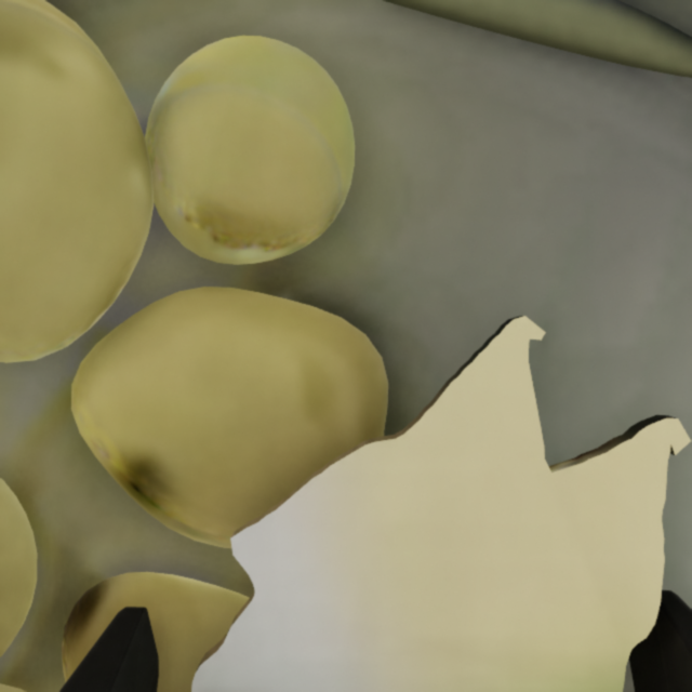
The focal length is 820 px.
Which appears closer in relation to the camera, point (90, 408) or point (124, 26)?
point (90, 408)

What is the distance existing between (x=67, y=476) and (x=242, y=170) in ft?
0.231

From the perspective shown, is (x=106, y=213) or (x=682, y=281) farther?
(x=682, y=281)

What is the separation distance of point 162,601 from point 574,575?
0.067 m

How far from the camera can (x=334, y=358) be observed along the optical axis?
12.4cm

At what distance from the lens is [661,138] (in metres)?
0.150

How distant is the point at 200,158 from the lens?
0.387ft

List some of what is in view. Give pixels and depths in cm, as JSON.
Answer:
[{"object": "dough ball", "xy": [239, 122], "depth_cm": 11.7}]

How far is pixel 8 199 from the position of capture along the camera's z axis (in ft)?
0.342

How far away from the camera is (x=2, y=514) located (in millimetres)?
132

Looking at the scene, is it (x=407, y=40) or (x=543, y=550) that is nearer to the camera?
(x=543, y=550)

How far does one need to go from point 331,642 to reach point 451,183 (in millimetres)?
87

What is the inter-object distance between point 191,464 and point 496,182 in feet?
0.247

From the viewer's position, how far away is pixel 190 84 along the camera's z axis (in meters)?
0.120

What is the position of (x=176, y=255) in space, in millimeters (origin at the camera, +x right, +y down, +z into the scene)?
(-31, -17, 151)

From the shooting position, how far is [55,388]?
15.2cm

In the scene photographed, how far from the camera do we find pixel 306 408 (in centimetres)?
12.0

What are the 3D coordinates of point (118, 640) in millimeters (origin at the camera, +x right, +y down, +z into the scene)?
(-28, 36, 100)
